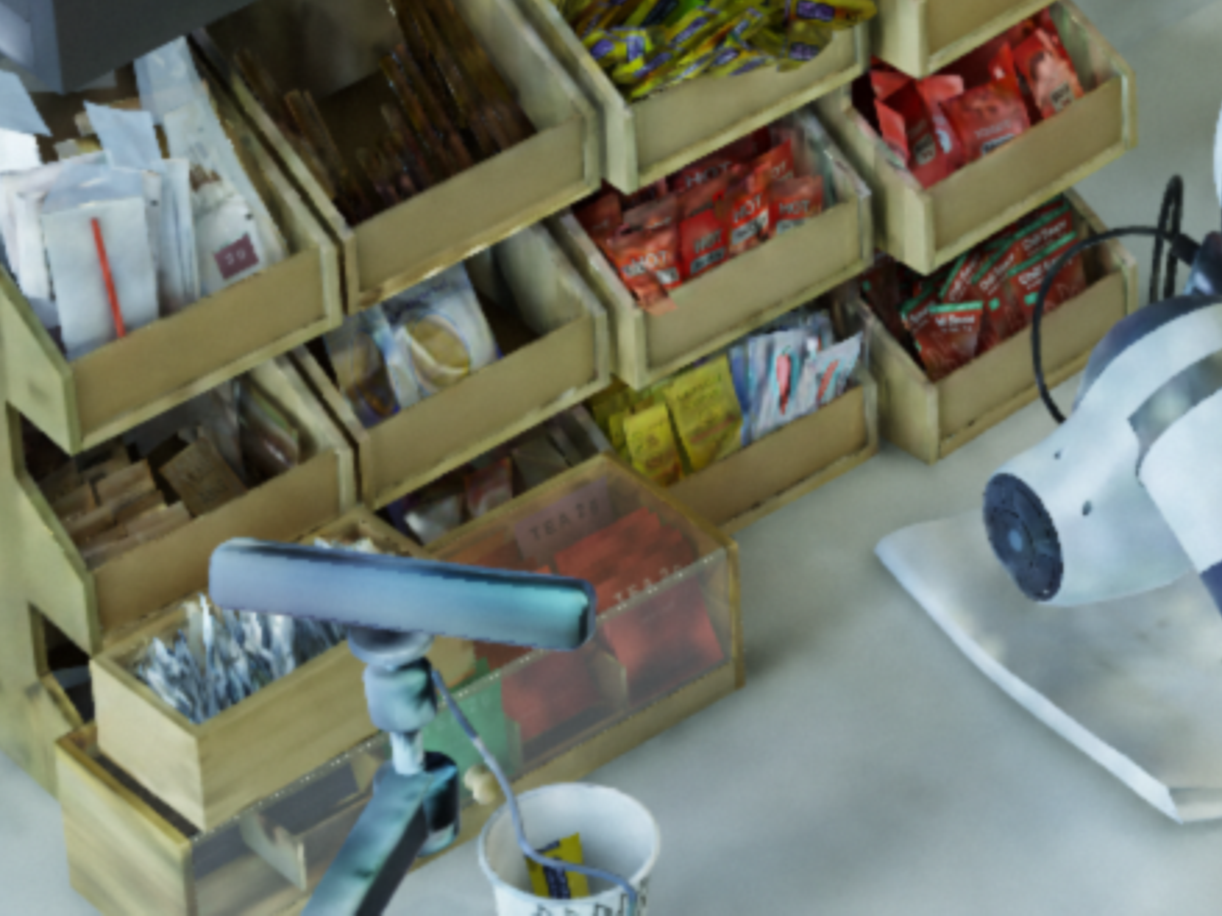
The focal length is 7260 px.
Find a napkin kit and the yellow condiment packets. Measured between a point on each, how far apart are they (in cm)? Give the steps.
Napkin kit: pixel (82, 232), depth ≈ 353.1 cm
Yellow condiment packets: pixel (666, 18), depth ≈ 375.9 cm
Difference in the image plane ≈ 29.7 cm
Depth difference = 375.9 − 353.1 = 22.8 cm
Total distance = √(difference in the image plane² + depth difference²) = √(29.7² + 22.8²) = 37.4 cm
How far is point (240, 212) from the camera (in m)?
3.617
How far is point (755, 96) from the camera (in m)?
3.784
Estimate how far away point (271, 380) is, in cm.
373.0
